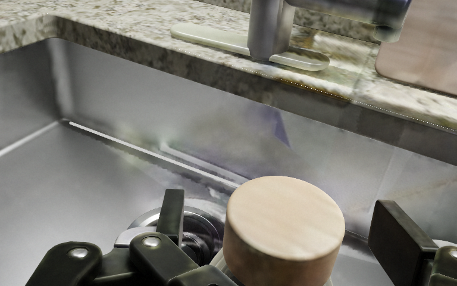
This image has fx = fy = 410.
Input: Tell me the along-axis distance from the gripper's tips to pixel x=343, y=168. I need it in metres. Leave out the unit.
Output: 0.249
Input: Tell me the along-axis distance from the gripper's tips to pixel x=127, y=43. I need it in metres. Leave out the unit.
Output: 0.348
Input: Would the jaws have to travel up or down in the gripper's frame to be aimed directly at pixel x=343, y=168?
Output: down
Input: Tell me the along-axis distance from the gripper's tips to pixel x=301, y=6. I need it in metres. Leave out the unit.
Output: 0.262
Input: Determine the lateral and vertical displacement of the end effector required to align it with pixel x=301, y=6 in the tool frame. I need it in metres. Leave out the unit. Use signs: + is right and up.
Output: (0.065, 0.084)
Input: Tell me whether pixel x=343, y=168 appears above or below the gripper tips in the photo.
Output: Above.
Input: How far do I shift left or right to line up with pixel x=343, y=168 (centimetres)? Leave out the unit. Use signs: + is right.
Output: 11.7
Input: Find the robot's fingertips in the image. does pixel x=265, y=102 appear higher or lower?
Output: Higher.
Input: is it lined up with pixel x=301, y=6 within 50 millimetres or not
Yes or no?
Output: No.
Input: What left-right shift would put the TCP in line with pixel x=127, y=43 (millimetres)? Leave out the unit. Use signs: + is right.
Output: -123
